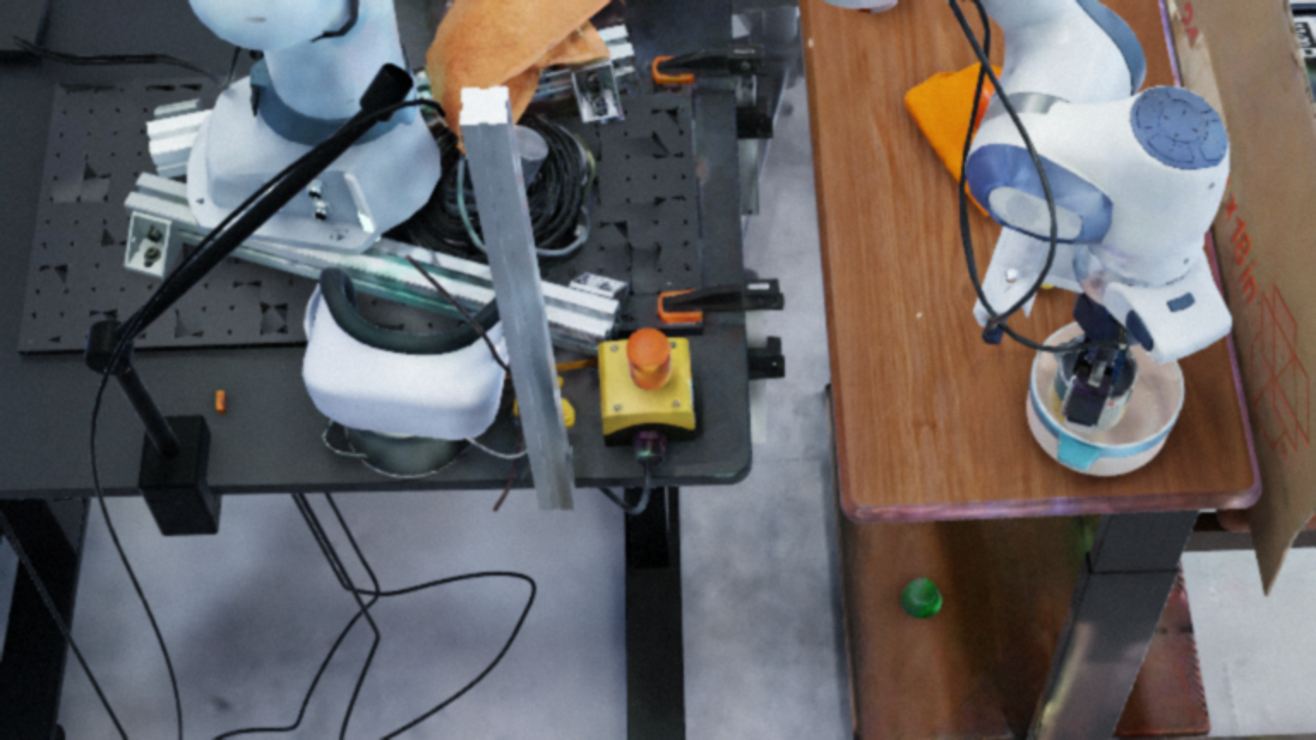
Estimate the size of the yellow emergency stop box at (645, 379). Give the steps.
Real size ≈ 11.4 cm
Edge pixels: (642, 329), (650, 462)
Size in the image = √((650 - 642)² + (462 - 329)²) = 133 px
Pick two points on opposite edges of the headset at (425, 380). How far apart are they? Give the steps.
Real size ≈ 16.9 cm
Edge pixels: (305, 331), (496, 409)
Size in the image = √((496 - 305)² + (409 - 331)²) = 206 px
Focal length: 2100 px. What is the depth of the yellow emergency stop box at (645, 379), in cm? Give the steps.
Distance = focal length × real size / size in the image = 2100 × 11.4 / 133 = 180.0 cm
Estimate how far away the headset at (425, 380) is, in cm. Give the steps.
Distance = focal length × real size / size in the image = 2100 × 16.9 / 206 = 172.3 cm
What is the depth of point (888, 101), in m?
1.96
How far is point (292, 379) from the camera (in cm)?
182.7
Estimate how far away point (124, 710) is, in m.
2.45
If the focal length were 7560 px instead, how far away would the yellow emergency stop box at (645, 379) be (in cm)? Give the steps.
Distance = focal length × real size / size in the image = 7560 × 11.4 / 133 = 648.0 cm
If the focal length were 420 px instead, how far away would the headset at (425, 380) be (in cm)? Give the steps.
Distance = focal length × real size / size in the image = 420 × 16.9 / 206 = 34.5 cm
